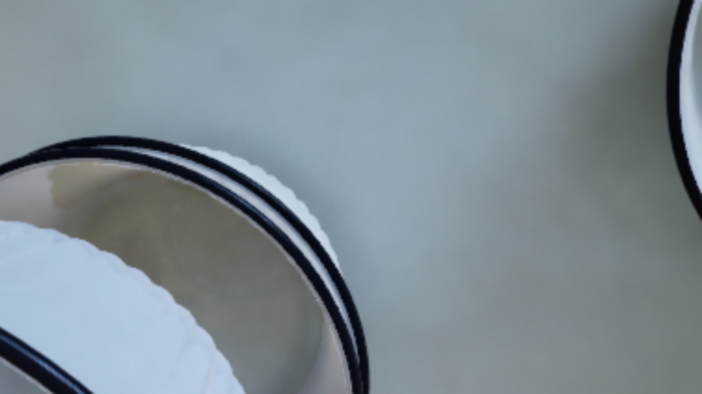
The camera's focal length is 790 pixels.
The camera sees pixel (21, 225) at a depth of 0.118 m.
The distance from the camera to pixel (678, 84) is 0.154 m.
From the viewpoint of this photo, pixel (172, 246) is 0.219 m away.
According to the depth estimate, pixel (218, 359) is 0.121 m from the camera.
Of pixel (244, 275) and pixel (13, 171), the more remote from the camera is pixel (244, 275).
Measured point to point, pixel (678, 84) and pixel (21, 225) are 0.119 m apart.
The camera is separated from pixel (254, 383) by 0.228 m.
